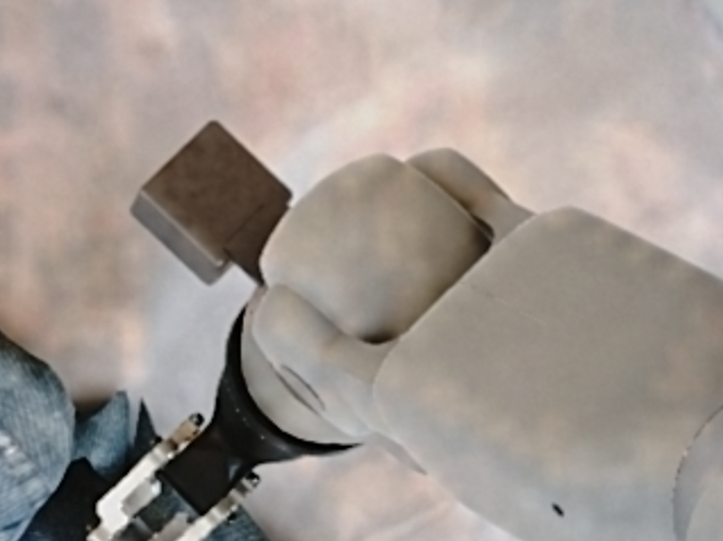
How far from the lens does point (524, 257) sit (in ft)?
6.950

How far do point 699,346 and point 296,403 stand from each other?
26.7 cm

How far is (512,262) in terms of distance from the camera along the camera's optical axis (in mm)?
2120

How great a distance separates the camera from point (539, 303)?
82.37 inches

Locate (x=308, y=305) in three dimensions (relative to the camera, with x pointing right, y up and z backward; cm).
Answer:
(-1.8, -1.2, -219.0)

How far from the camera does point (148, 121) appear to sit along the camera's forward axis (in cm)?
269.5

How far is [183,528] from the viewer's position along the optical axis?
7.881 feet

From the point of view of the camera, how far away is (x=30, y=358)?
8.317ft

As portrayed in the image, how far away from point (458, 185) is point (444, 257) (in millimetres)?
34

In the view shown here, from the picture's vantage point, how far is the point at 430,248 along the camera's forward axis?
2178mm

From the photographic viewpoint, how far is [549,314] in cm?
208.4

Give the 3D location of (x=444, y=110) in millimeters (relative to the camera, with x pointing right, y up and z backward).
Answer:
(36, 69, -2720)

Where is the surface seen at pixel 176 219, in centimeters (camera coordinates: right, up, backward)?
(-6.6, 1.8, -227.0)

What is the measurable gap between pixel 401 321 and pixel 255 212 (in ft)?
0.392

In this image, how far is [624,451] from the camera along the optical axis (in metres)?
2.013
